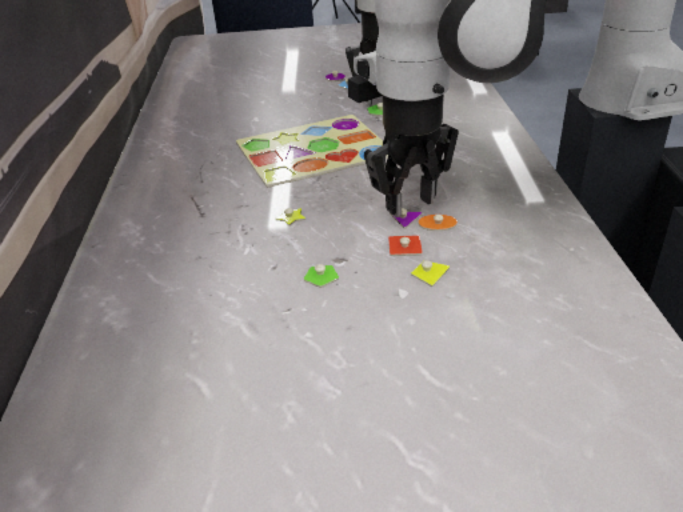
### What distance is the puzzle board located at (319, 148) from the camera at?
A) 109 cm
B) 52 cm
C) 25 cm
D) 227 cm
A

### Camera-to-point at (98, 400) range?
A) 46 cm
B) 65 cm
B

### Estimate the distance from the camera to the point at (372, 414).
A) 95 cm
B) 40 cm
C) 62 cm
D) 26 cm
C

